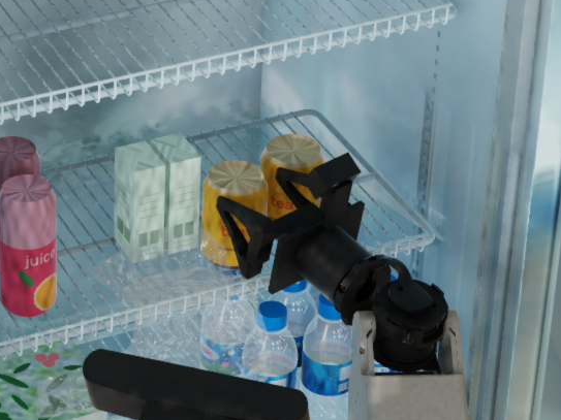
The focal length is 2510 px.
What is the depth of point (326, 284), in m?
2.275
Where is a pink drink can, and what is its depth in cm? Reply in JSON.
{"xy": [29, 248], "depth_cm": 228.7}
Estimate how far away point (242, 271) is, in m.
2.324
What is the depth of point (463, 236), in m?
2.423
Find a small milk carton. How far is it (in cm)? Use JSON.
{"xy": [141, 186], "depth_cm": 236.2}
